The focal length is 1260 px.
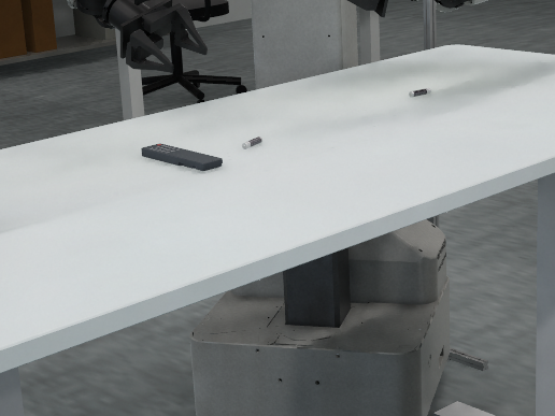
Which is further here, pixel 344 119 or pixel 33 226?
pixel 344 119

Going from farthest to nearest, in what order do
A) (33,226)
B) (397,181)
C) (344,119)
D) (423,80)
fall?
(423,80) → (344,119) → (397,181) → (33,226)

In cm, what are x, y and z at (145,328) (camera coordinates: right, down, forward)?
(-35.7, 32.6, 339.3)

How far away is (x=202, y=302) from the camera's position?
3558 mm

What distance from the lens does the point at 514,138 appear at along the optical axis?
6.143ft

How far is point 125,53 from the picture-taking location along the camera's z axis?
1.947m

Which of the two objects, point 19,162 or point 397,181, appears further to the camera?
point 19,162

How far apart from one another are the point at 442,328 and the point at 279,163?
1.174 meters

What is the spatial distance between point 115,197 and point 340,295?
1.091 metres

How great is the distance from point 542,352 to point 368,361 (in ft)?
1.141

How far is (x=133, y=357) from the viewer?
3.207 m

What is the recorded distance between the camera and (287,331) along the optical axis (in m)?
2.679

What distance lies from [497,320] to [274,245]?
6.470 ft

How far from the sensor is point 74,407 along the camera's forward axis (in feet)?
9.642

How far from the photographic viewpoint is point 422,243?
281.1cm

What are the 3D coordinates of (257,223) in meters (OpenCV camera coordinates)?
(-0.024, 0.018, 1.536)

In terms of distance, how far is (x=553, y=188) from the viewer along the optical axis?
93.33 inches
